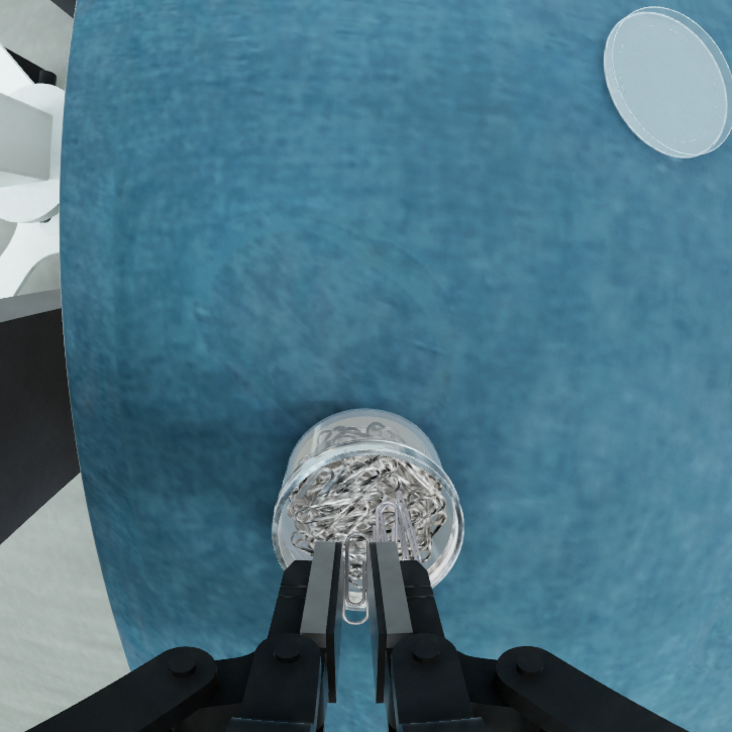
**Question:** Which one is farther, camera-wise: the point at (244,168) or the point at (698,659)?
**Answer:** point at (698,659)

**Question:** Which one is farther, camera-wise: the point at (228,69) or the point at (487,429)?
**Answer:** point at (487,429)

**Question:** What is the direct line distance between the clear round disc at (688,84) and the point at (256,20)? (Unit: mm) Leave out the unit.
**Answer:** 167

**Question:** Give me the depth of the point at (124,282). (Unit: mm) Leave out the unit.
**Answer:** 167

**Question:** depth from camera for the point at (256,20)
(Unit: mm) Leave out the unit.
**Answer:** 149

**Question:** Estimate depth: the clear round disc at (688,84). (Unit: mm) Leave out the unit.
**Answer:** 157

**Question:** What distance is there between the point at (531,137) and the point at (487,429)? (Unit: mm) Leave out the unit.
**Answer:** 106

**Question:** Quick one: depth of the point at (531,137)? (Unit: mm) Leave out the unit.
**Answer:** 162

